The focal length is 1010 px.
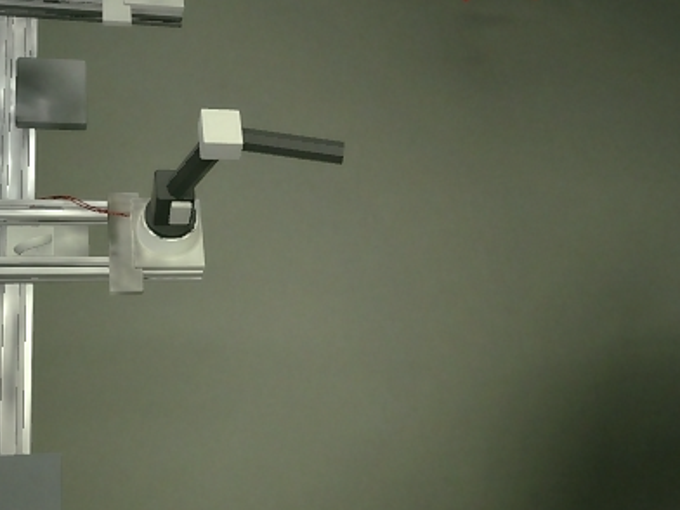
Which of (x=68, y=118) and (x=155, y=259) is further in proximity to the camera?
(x=68, y=118)

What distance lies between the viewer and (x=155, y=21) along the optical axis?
1797 mm

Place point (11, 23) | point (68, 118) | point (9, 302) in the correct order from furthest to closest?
point (11, 23), point (68, 118), point (9, 302)

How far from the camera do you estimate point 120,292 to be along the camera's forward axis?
1475 millimetres

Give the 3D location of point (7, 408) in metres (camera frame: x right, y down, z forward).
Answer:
(-0.454, 0.210, 1.385)

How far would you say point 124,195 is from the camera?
156.0cm

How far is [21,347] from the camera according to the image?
4.740ft

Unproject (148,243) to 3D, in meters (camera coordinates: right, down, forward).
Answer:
(-0.285, -0.017, 1.502)

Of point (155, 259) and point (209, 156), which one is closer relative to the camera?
point (209, 156)

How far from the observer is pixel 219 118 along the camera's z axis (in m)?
1.281

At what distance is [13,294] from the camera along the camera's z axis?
1475mm

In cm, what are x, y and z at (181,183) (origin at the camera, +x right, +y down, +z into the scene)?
(-21.9, -9.9, 139.0)

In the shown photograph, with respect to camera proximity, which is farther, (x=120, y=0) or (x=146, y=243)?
(x=120, y=0)

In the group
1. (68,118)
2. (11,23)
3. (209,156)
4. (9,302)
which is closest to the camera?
(209,156)

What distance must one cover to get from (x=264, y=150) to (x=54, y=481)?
0.519 m

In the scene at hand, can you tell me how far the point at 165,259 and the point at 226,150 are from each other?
0.297 m

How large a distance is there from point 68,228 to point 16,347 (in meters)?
0.208

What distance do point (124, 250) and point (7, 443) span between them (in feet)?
1.061

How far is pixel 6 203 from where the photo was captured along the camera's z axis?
151.5 centimetres

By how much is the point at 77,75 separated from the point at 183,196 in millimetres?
403

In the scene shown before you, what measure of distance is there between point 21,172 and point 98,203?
0.141 m

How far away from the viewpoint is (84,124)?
1.640 metres

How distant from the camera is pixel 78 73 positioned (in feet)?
5.540
